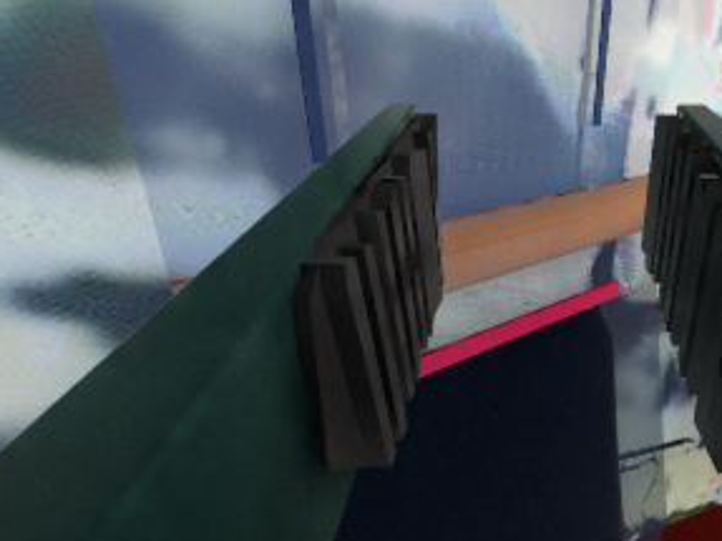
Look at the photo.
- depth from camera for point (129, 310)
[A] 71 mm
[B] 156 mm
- [B]
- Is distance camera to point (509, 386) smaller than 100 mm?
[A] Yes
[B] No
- [B]
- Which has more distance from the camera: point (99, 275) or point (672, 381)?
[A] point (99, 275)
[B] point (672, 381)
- [B]
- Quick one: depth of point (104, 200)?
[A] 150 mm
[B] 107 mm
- [A]
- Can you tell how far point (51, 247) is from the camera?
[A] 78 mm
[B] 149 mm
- [B]
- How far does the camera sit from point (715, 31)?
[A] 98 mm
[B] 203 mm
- [B]
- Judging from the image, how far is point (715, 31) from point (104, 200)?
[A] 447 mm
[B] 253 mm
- [B]
